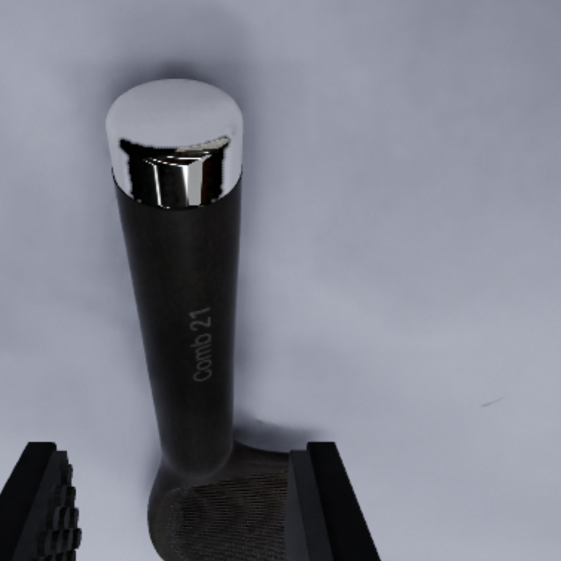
[request] What is the lateral distance, with direction, from the gripper tips to pixel (100, 558)?
A: 4.3 cm left
B: 4.3 cm right
[reply] A: 4.3 cm left
[request] how much distance between gripper fingers and pixel (307, 115)
A: 3.0 cm
B: 6.7 cm
[reply] B: 6.7 cm
[request] In the approach direction, what's the distance between the fingertips and pixel (100, 558)?
A: 17.1 cm
B: 8.7 cm
[reply] B: 8.7 cm
